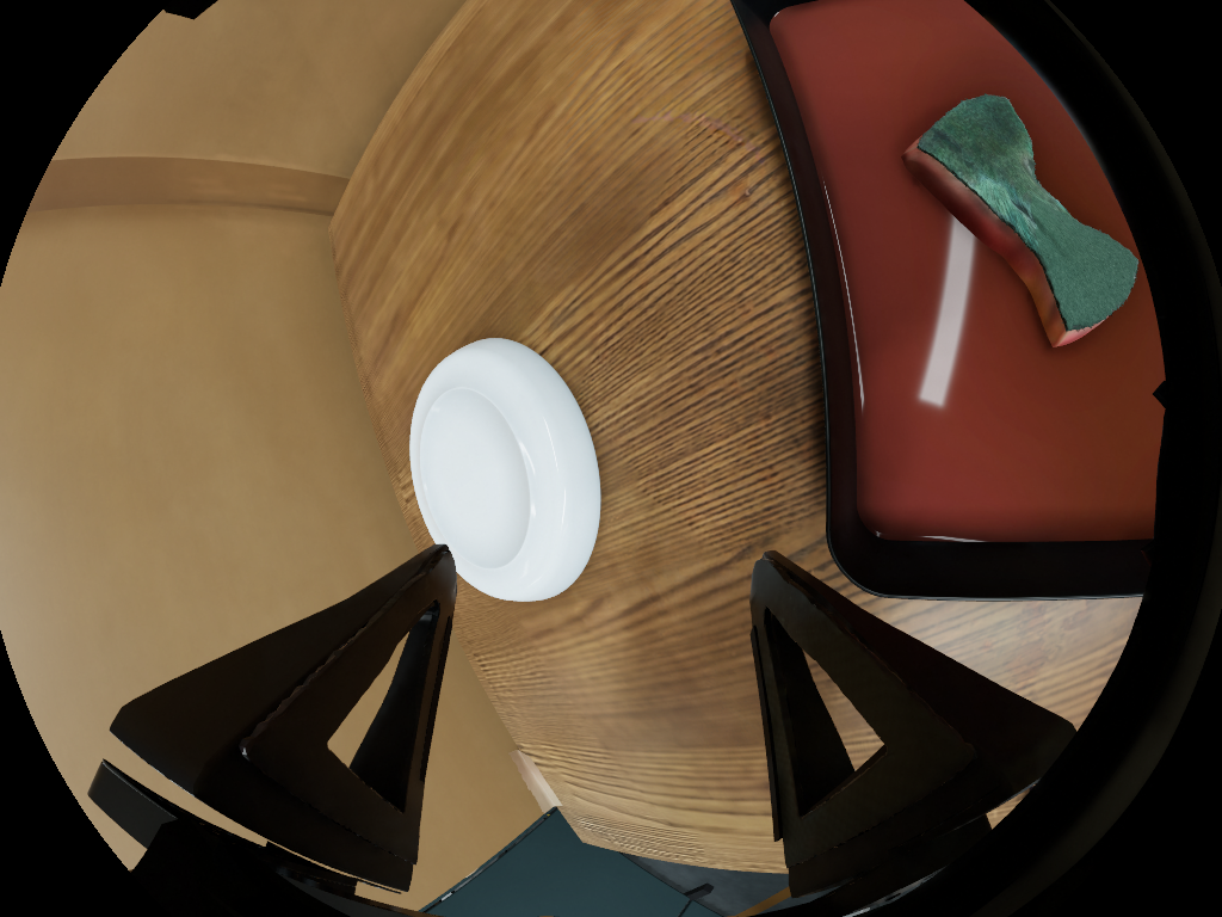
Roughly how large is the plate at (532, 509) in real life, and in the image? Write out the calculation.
Physical size ≈ 16.5 cm
Edges: (473, 342), (537, 600)
Size in the image = √((537 - 473)² + (600 - 342)²) = 266 px
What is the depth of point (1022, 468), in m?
0.11
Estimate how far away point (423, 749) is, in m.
0.07
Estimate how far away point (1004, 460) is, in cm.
11.6
